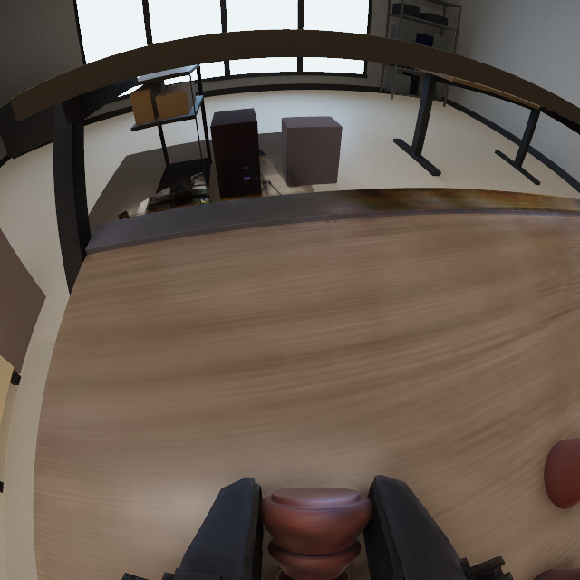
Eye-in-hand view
pixel [387, 497] vs pixel [480, 330], which is further away
Answer in a sentence.
Answer: Pixel [480, 330] is further away.
Which object has the greater depth, pixel [91, 319] or pixel [194, 256]? Answer in a sentence.
Answer: Pixel [194, 256], it's more distant.
Compare pixel [449, 256] with pixel [448, 375]: which one is closer to the camera? Answer in a sentence.
Answer: Pixel [448, 375] is the nearer one.
How far is pixel [451, 218] from me, looking through this camera, in cm? Tell me briefly.
Answer: Looks like 21.6 centimeters.
